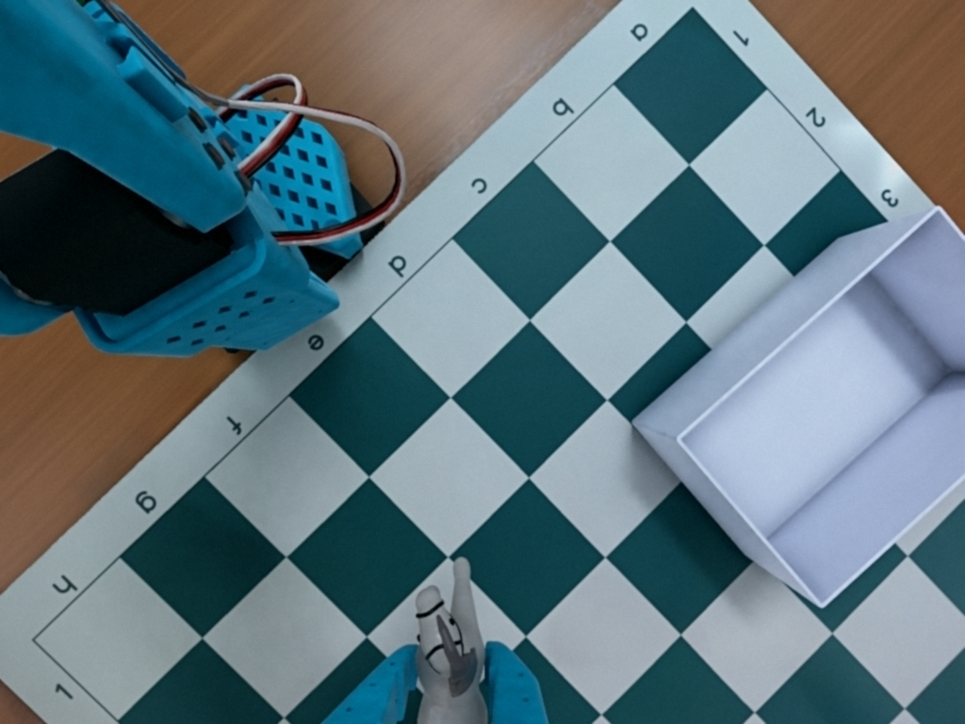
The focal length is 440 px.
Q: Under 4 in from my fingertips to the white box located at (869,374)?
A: No
